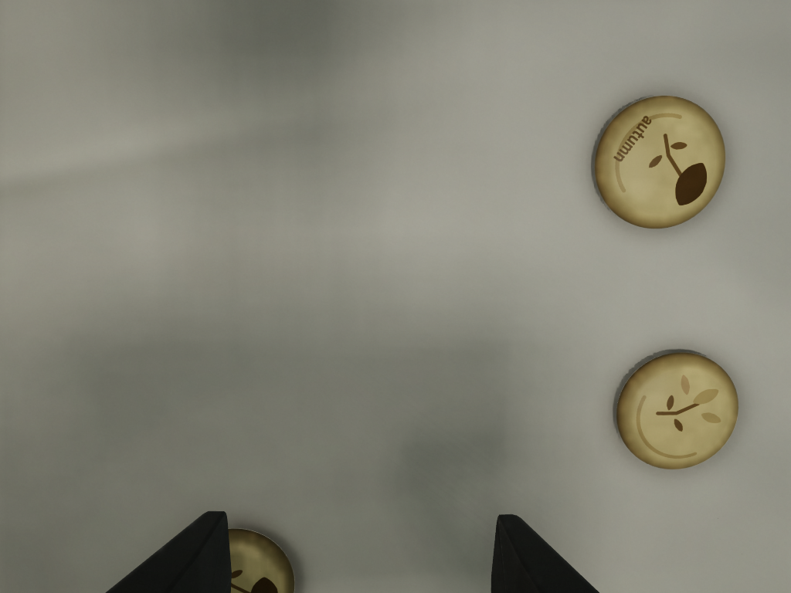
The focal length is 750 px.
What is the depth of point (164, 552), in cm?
9.1
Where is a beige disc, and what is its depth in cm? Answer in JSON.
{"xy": [691, 403], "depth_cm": 15.0}
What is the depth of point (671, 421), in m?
0.15
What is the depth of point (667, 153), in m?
0.14
